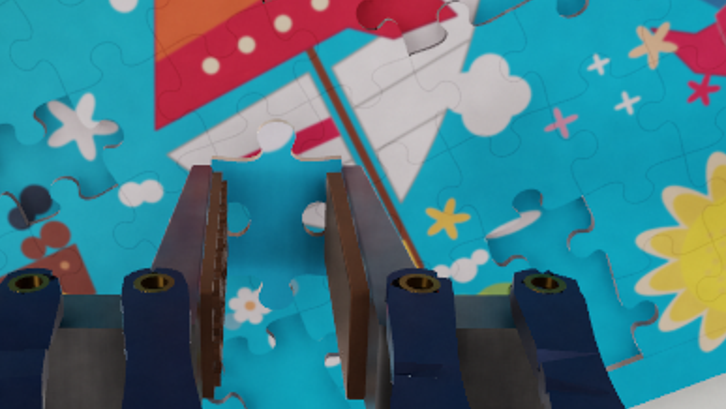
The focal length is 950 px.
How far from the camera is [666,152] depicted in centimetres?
25.5

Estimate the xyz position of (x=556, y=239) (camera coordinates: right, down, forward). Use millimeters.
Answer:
(52, 9, 265)

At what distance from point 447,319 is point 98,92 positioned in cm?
13.4

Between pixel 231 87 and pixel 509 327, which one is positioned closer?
pixel 509 327

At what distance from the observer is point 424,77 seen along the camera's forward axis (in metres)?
0.24

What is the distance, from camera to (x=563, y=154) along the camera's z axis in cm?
25.2

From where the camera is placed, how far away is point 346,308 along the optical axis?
0.16 metres

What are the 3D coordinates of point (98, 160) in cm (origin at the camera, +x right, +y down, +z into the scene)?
(-6.9, -1.1, 24.1)

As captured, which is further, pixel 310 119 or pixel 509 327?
pixel 310 119

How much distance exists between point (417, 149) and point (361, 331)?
10.2 centimetres

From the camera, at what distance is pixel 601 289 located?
27.2cm

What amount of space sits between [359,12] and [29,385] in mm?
146

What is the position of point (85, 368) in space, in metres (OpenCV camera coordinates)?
(-0.041, 0.024, 0.136)

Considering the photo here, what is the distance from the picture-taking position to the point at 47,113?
0.23 meters

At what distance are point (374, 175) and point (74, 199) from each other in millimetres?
79

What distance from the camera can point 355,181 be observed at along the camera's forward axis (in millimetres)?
191

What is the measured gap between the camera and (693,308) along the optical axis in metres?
0.28

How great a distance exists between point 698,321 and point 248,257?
0.458 ft

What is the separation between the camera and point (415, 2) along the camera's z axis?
23.4 centimetres

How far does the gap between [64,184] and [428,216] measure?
0.316ft
